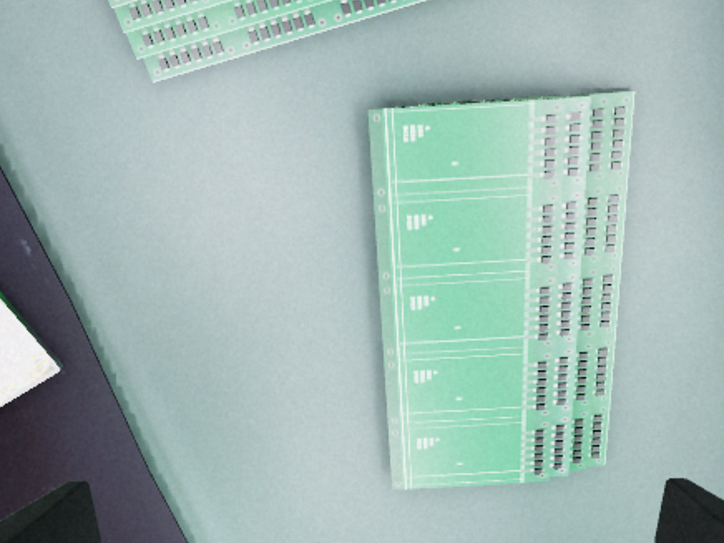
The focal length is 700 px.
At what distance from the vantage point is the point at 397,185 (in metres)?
0.294

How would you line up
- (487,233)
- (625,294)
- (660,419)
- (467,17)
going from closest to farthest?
(467,17) → (487,233) → (625,294) → (660,419)

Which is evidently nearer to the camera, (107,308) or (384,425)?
(107,308)

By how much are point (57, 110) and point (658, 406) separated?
0.316m

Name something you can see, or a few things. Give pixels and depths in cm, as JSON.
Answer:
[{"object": "green circuit board", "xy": [601, 404], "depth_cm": 34.9}]

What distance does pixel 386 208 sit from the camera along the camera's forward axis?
0.979 feet

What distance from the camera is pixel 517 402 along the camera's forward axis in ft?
1.104

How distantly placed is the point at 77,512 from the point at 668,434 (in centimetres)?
32.7

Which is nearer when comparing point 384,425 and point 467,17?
point 467,17

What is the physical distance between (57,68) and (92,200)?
0.186ft

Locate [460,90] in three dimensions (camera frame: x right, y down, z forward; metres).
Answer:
(0.042, -0.076, 0.291)

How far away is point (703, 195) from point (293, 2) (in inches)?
7.75

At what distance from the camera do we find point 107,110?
0.975ft

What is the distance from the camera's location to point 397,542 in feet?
1.281

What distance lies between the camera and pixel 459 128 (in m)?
0.284

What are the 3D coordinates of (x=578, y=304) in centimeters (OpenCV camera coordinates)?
(10.0, 1.5, 31.9)

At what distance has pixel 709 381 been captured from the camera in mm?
346

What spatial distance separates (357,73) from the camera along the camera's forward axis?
28.9 centimetres
